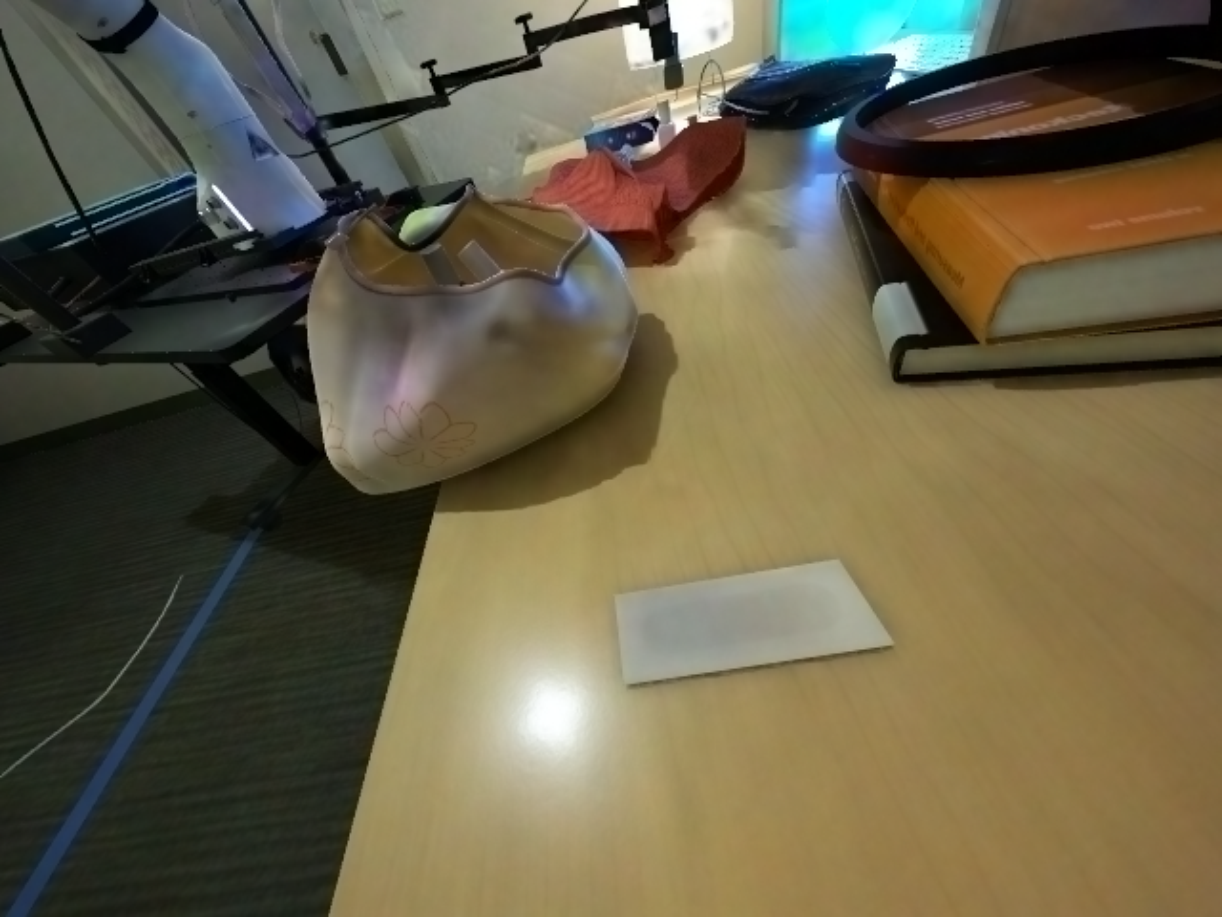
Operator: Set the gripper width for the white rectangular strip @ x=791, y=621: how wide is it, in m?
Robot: I'd put it at 0.036 meters.
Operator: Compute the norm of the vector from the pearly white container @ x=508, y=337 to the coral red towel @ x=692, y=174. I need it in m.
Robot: 0.423 meters or so.
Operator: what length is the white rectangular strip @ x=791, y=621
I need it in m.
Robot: 0.096 meters, roughly.
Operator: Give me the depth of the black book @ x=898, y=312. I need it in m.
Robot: The black book @ x=898, y=312 sits about 0.237 meters away.
